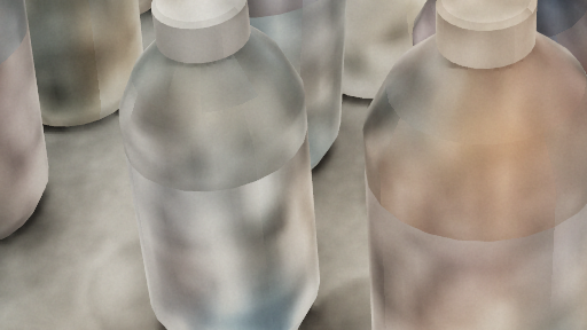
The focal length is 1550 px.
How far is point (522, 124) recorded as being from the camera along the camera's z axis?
0.55 meters

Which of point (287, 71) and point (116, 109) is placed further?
point (116, 109)

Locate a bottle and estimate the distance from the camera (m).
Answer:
(229, 76), 0.605 m

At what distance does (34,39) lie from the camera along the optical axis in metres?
0.79

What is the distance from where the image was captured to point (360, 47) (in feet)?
2.60

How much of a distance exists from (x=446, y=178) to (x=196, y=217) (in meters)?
0.12

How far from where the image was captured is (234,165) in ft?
2.00

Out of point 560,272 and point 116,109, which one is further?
point 116,109

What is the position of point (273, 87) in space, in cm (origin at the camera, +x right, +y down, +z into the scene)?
(-0.8, -3.1, 61.3)

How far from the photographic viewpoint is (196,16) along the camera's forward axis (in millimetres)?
596

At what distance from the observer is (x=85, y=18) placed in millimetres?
782

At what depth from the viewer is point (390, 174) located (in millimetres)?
567

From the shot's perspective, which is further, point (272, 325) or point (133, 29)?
point (133, 29)

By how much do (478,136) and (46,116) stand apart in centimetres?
33.4

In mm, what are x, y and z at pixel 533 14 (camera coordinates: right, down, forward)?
(85, -53, 546)

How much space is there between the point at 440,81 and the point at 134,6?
0.960 feet

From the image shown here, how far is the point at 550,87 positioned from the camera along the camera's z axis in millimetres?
554

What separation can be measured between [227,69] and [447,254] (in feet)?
0.37
